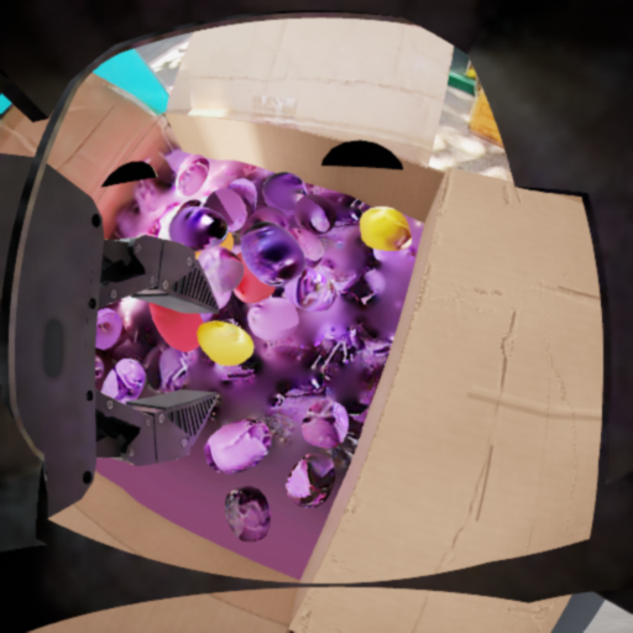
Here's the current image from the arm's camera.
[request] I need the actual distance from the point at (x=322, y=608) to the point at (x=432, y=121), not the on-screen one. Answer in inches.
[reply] approx. 14.0 in
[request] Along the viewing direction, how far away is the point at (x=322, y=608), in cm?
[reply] approx. 13.2 cm
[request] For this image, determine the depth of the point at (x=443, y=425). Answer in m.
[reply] approx. 0.157 m
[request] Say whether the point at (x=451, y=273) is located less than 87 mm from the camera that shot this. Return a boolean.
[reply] false
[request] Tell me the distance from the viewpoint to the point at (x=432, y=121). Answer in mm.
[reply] approx. 208 mm
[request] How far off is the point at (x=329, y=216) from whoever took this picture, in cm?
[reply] approx. 25.5 cm
